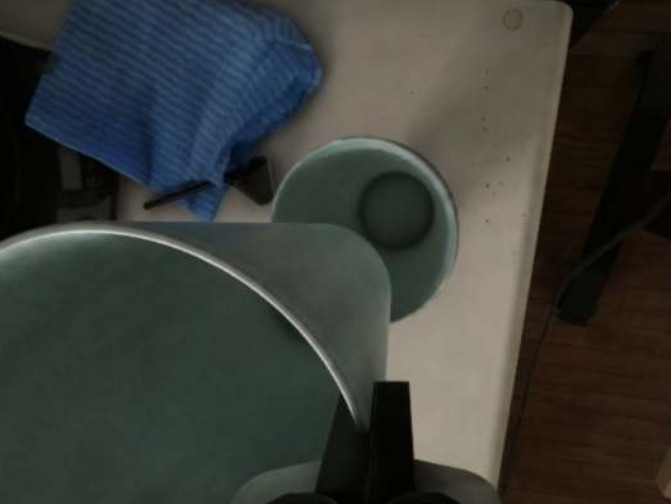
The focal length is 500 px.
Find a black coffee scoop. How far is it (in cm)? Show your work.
Position in the image: (259, 180)
Endpoints: (231, 185), (271, 179)
Apparent size = √((271 − 231)² + (185 − 179)²) = 40 px
True size ≈ 2.8 cm
Depth = focal length × true size ÷ apparent size = 500 × 2.8 ÷ 40 = 35.0 cm
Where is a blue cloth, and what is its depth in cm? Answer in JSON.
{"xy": [224, 64], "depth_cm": 34.2}
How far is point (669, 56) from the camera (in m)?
1.006
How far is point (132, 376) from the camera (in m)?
0.143
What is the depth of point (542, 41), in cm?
32.7
